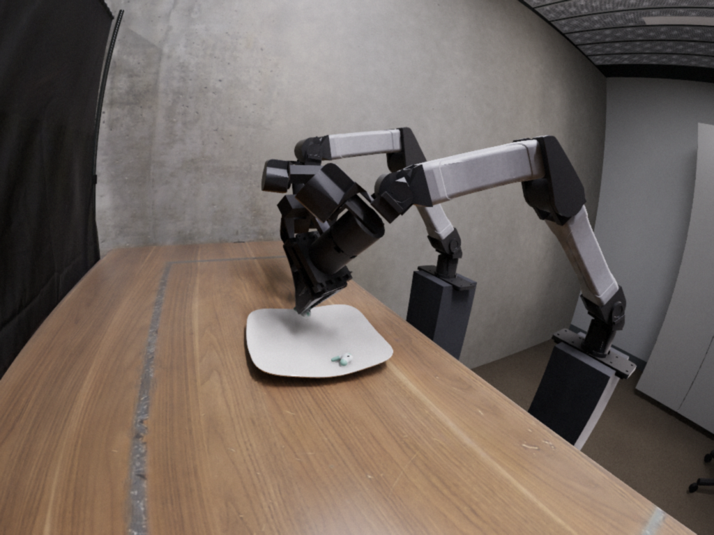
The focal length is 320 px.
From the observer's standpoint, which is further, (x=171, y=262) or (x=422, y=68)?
(x=422, y=68)

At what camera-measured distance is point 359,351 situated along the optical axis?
0.48 meters

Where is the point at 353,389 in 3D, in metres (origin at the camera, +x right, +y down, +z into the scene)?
(-0.004, 0.163, 0.408)

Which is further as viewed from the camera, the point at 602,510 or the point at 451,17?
the point at 451,17

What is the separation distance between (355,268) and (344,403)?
1017 millimetres

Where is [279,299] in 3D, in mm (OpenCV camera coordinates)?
(-166, 68, 675)

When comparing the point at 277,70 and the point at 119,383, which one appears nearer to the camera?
the point at 119,383

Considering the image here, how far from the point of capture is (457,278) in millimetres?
925

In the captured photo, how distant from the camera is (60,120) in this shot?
0.48 metres

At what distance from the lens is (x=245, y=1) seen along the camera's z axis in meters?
0.85

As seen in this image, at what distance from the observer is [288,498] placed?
23.5 cm

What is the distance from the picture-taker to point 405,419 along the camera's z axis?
35.7cm

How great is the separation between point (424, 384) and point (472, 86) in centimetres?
150.8

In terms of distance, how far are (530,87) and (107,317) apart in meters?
2.20

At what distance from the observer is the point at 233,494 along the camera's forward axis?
22.8cm

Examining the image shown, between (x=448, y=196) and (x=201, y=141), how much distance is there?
940mm

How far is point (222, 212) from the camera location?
1.08m

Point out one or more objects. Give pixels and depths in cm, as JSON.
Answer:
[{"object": "white dish", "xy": [300, 342], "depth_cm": 50.0}]
